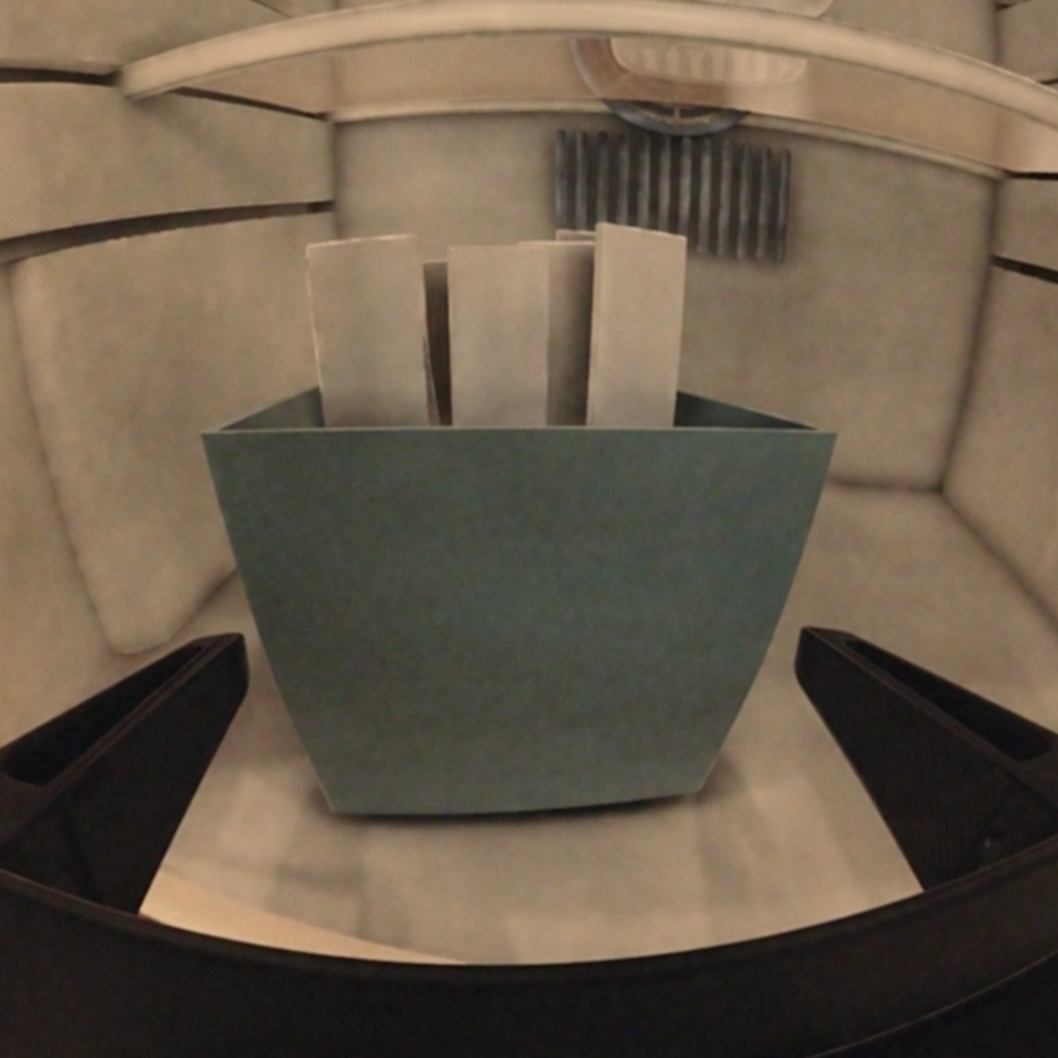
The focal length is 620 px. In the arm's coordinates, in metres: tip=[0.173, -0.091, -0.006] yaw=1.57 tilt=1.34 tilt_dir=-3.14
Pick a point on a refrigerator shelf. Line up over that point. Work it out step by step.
Refrigerator shelf: pixel (451, 65)
Spot straight below the gripper: (518, 770)
Error right in the picture ~ -0.017 m
Error up in the picture ~ 0.110 m
Picture right, in the arm's axes = (cos(yaw), sin(yaw)) = (cos(1.57), sin(1.57)) = (0.001, 1.000)
Picture up, in the arm's axes = (-sin(yaw), cos(yaw)) = (-1.000, 0.001)
Move = error right * picture right + error up * picture up = -0.017 * (0.001, 1.000) + 0.110 * (-1.000, 0.001) = (-0.110, -0.017) m
Goal = tip + move = (0.173, -0.091) + (-0.110, -0.017) = (0.063, -0.108) m
Length of the move = sqrt((-0.110)**2 + (-0.017)**2) = 0.111 m
Lined up already (within 0.02 m)? 0.111 >= 0.02, so no
